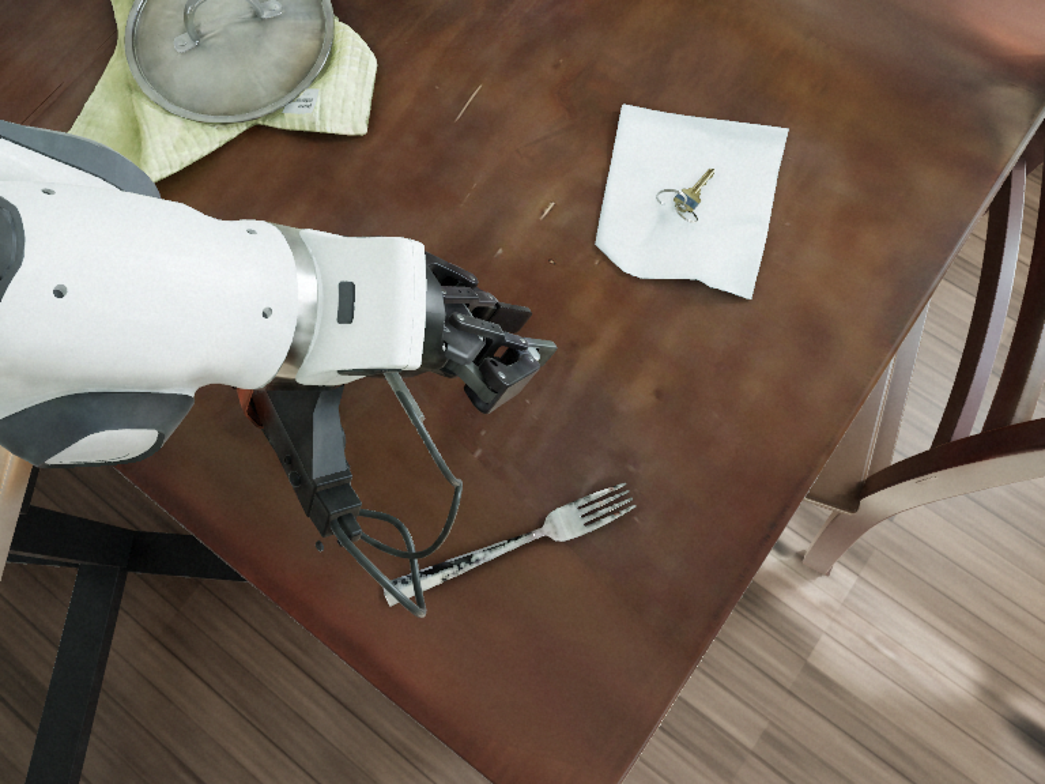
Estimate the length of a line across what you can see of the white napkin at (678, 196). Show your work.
Physical size ~ 14.3 cm
Edges: (607, 182), (769, 214)
Apparent size = sqrt((769 - 607)**2 + (214 - 182)**2) = 165 px
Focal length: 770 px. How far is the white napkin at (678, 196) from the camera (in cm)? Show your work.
Depth = focal length * physical size / apparent size = 770 * 14.3 / 165 = 66.7 cm
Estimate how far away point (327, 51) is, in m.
0.708
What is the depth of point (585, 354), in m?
0.634
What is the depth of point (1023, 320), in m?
0.697
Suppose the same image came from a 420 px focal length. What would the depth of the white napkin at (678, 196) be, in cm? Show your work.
Depth = focal length * physical size / apparent size = 420 * 14.3 / 165 = 36.4 cm
